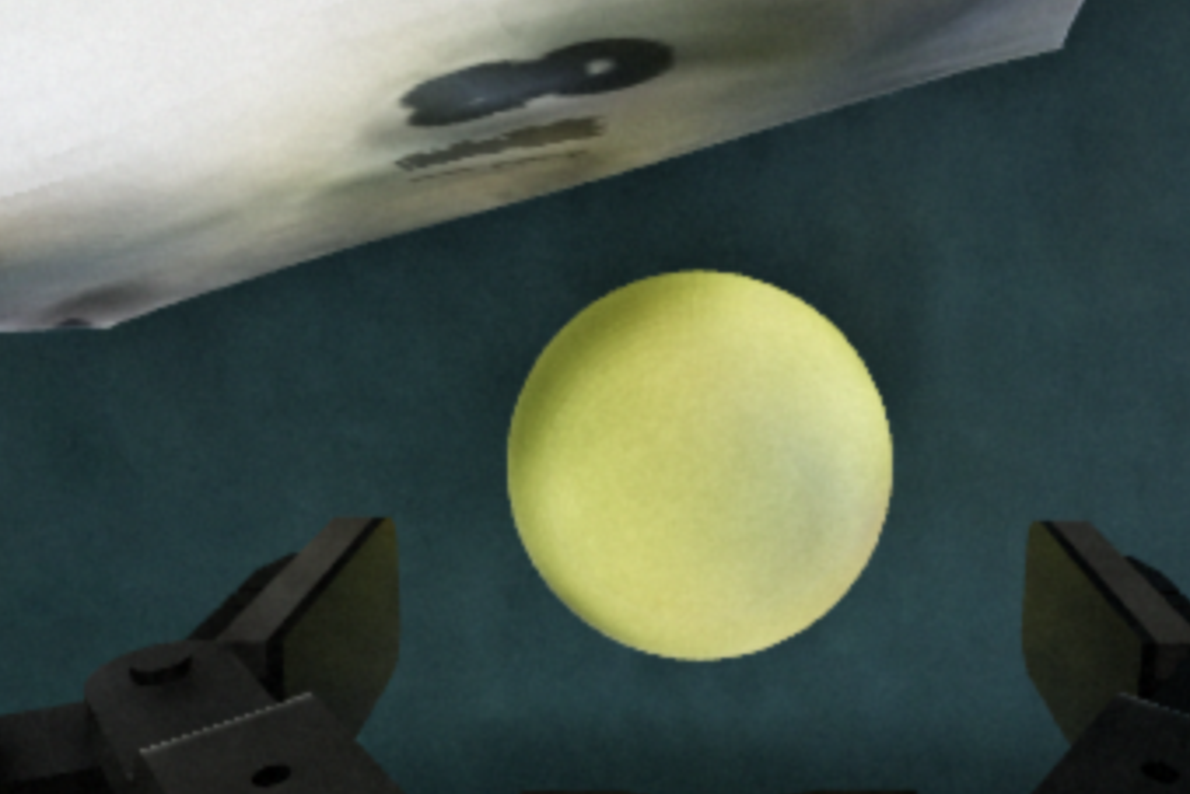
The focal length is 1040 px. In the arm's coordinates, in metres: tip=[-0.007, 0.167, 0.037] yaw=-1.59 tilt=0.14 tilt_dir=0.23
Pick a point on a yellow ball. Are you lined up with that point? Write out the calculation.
Yellow ball: pixel (698, 435)
Where the gripper would land: (715, 557)
Gap right in the picture ≈ -0.002 m
Gap up in the picture ≈ 0.018 m
Picture right, in the arm's axes = (cos(yaw), sin(yaw)) = (cos(-1.59), sin(-1.59)) = (-0.019, -1.000)
Picture up, in the arm's axes = (-sin(yaw), cos(yaw)) = (1.000, -0.019)
Move = gap right * picture right + gap up * picture up = -0.002 * (-0.019, -1.000) + 0.018 * (1.000, -0.019) = (0.018, 0.002) m
Goal = tip + move = (-0.007, 0.167) + (0.018, 0.002) = (0.011, 0.169) m
Length of the move = sqrt(0.018^2 + 0.002^2) = 0.018 m
Lined up (within 0.02 m)? 0.018 < 0.02, so yes
